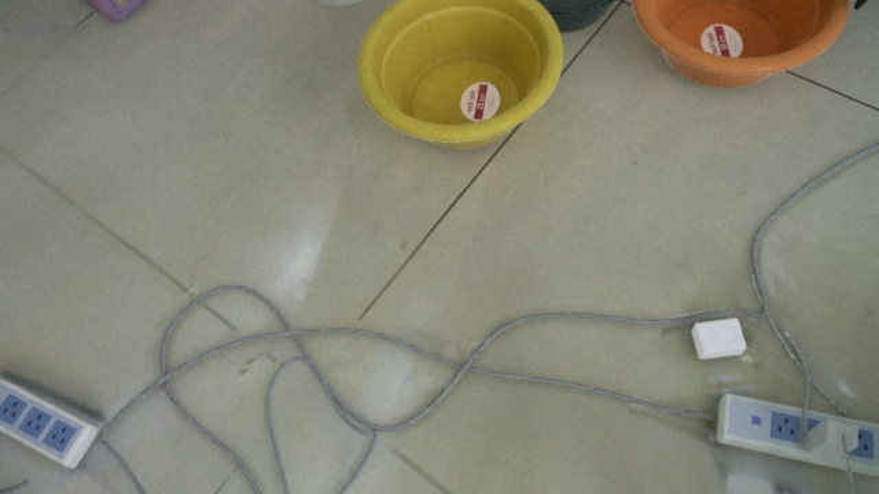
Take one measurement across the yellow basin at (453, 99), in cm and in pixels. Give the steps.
Real size ≈ 29.0 cm
Edges: (357, 74), (560, 74)
Size in pixels = 560 - 357 = 203 px
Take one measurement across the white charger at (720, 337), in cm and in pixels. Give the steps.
Real size ≈ 5.9 cm
Edges: (693, 341), (742, 335)
Size in pixels = sqrt((742 - 693)^2 + (341 - 335)^2) = 49 px
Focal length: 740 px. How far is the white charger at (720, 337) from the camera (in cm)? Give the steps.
Distance from the camera = focal length * real size / size in pixels = 740 * 5.9 / 49 = 89.1 cm
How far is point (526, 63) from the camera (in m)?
1.140
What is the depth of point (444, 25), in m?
1.172
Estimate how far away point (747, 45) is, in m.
1.158
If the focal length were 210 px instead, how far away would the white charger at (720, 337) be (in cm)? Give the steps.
Distance from the camera = focal length * real size / size in pixels = 210 * 5.9 / 49 = 25.3 cm
